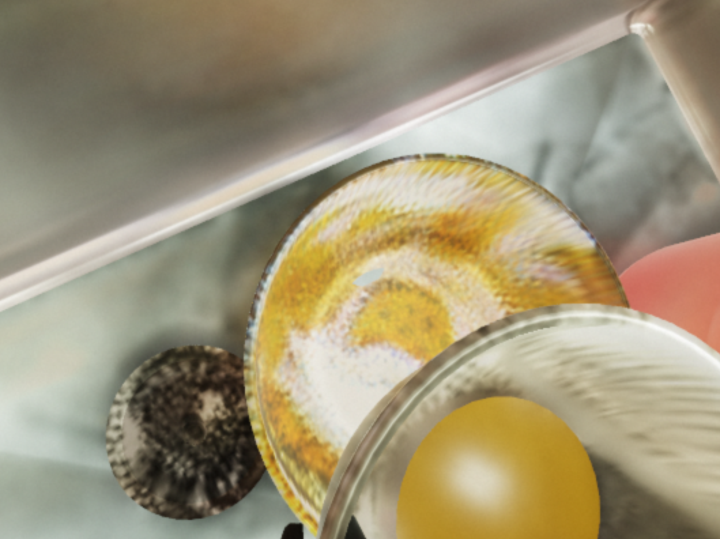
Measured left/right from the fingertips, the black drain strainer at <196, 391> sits 5 cm left.
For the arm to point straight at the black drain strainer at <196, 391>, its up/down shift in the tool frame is 6 cm down.
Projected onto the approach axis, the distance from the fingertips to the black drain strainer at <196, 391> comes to 12 cm.
